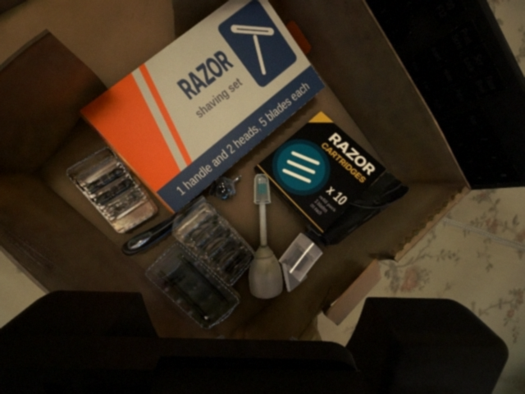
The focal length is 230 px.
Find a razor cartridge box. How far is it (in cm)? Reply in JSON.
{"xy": [342, 202], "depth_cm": 22.9}
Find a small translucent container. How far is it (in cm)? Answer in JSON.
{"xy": [301, 258], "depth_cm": 23.4}
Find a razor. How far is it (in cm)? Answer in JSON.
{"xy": [138, 247], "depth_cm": 21.4}
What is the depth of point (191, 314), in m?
0.23
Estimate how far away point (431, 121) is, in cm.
19.2
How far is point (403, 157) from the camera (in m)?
0.24
